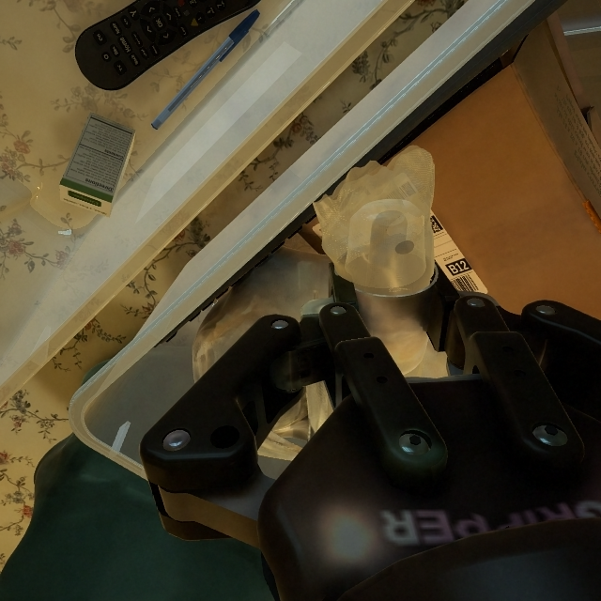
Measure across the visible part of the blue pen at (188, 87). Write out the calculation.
Physical size ≈ 11.6 cm
Edges: (153, 127), (232, 40)
Size in pixels = √((232 − 153)² + (127 − 40)²) = 118 px
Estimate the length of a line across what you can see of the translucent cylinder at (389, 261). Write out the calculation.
Physical size ≈ 3.6 cm
Edges: (334, 264), (434, 260)
Size in pixels = √((434 − 334)² + (264 − 260)²) = 100 px
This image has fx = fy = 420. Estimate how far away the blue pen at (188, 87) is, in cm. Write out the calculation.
Depth = focal length × physical size / size in pixels = 420 × 11.6 / 118 = 41.3 cm
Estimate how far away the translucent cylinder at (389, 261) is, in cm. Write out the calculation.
Depth = focal length × physical size / size in pixels = 420 × 3.6 / 100 = 15.1 cm
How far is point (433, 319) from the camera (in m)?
0.150
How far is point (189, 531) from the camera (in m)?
0.092
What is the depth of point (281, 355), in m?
0.122
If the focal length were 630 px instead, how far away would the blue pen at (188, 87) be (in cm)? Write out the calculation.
Depth = focal length × physical size / size in pixels = 630 × 11.6 / 118 = 61.9 cm
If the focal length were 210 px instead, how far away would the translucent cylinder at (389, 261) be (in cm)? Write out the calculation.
Depth = focal length × physical size / size in pixels = 210 × 3.6 / 100 = 7.6 cm
